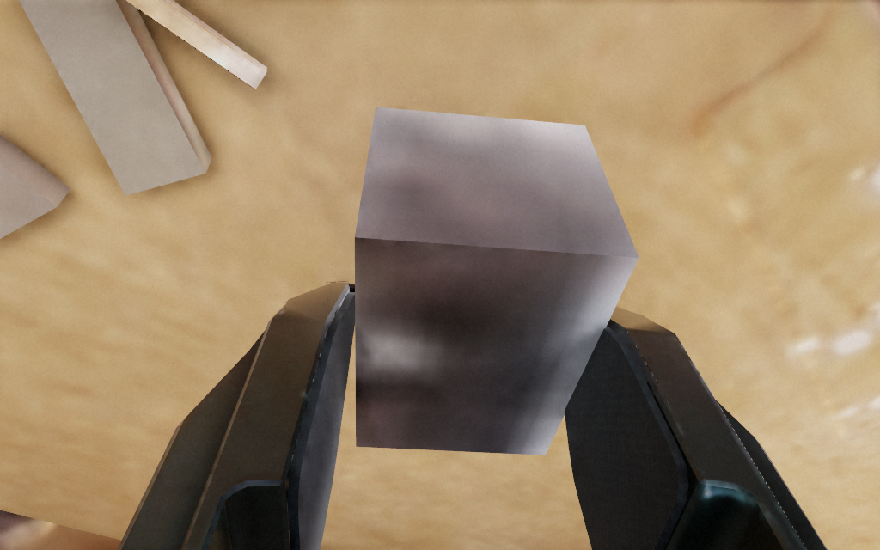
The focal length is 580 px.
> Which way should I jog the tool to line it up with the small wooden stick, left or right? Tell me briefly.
Hmm, left.
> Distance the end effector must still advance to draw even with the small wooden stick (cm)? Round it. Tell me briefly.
Roughly 5 centimetres.
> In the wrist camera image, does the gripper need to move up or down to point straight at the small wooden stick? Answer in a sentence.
Camera frame says up.
